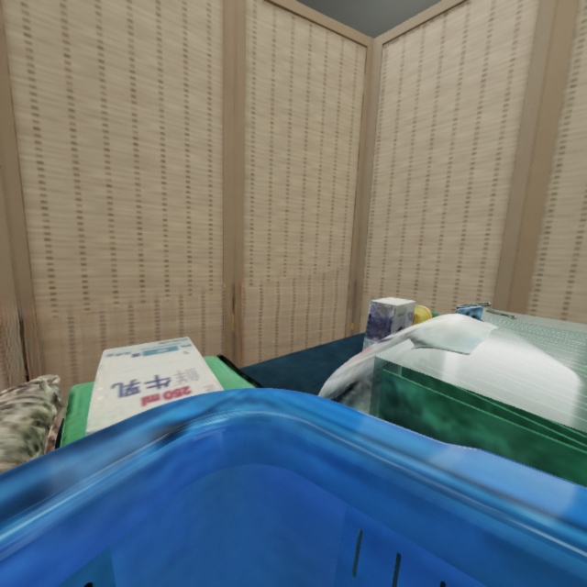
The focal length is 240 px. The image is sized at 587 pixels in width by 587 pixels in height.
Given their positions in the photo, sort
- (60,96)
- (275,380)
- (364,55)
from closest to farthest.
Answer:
1. (275,380)
2. (60,96)
3. (364,55)

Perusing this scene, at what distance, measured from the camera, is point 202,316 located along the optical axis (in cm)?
77.0

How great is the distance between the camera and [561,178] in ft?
2.088

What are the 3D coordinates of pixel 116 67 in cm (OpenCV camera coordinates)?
(-44.3, -56.4, 60.0)

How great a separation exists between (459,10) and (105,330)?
4.625 ft

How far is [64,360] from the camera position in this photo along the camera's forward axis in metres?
0.617

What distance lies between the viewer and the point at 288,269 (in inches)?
34.93

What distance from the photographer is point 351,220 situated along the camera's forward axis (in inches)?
38.40

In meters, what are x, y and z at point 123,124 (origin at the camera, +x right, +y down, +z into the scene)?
(-0.438, -0.436, 0.620)

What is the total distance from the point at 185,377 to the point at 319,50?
113.3cm

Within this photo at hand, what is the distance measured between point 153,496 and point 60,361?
813 millimetres

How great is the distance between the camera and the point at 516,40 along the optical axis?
0.667 meters

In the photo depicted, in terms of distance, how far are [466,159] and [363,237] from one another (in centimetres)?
39.1

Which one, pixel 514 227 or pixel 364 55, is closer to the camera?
pixel 514 227

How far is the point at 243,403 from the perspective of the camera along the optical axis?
0.210 ft

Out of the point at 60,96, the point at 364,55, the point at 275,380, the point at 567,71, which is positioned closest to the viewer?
the point at 275,380

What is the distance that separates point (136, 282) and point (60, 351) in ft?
0.800

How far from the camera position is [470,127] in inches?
29.37

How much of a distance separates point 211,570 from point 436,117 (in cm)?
110.2

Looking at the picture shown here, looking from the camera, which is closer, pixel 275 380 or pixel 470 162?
pixel 275 380

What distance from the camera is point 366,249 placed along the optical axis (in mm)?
980

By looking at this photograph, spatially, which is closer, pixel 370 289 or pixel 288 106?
pixel 288 106

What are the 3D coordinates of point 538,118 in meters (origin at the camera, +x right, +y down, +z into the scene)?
(0.661, -0.471, 0.649)
